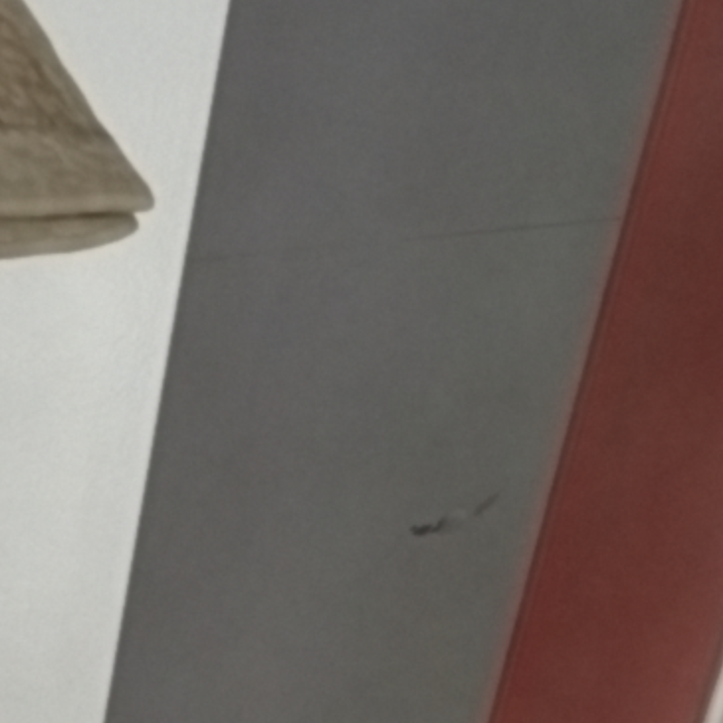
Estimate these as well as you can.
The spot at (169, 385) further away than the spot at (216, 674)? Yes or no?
No
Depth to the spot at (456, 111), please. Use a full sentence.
The spot at (456, 111) appears at a camera distance of 1.88 metres.
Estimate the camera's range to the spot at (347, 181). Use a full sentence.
Along the camera's viewing axis, the spot at (347, 181) is 1.79 metres out.
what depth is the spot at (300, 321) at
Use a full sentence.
Along the camera's viewing axis, the spot at (300, 321) is 1.84 metres out.
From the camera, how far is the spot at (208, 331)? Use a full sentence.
The scene depth at the spot at (208, 331) is 1.74 metres.
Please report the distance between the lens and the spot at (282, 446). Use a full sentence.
The camera sees the spot at (282, 446) at a depth of 1.92 metres.
